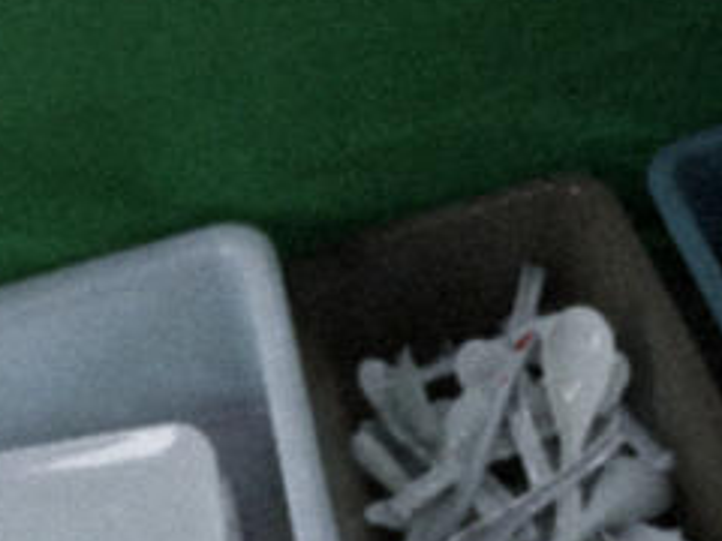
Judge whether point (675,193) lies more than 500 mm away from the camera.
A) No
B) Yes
B)
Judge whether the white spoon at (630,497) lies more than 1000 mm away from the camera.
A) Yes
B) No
B)
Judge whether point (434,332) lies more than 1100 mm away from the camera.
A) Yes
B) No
B)
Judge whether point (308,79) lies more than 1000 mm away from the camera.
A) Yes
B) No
B)
